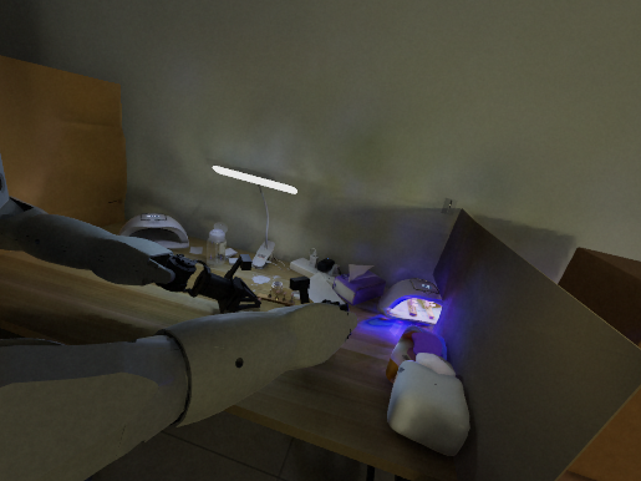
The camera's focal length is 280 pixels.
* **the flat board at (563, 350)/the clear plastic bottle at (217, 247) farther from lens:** the clear plastic bottle
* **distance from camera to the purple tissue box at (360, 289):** 86 cm
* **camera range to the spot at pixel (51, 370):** 19 cm
